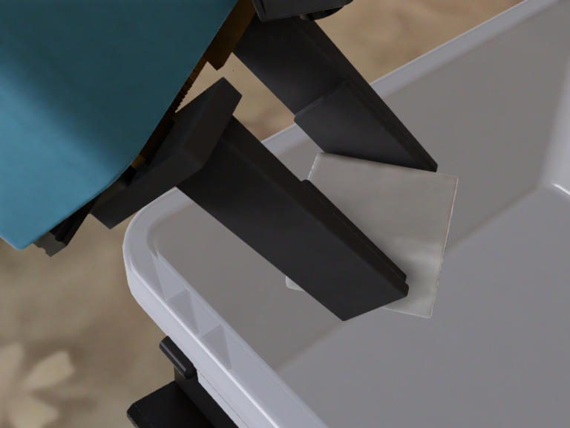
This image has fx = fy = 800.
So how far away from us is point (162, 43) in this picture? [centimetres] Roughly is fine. approx. 16 cm
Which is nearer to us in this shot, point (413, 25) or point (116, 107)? point (116, 107)
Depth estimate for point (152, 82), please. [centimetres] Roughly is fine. approx. 16 cm
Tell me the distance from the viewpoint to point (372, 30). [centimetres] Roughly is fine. approx. 63 cm
